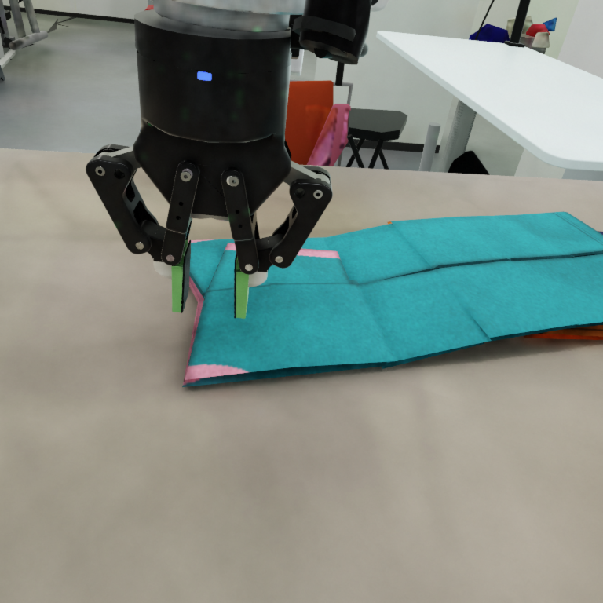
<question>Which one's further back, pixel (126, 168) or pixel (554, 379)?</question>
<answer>Pixel (554, 379).</answer>
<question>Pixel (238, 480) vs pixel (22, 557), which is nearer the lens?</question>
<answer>Pixel (22, 557).</answer>
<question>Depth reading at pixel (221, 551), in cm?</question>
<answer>25.2 cm.</answer>
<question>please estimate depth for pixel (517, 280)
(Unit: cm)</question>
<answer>43.6 cm.</answer>
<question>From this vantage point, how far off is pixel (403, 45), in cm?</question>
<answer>162.7 cm.</answer>
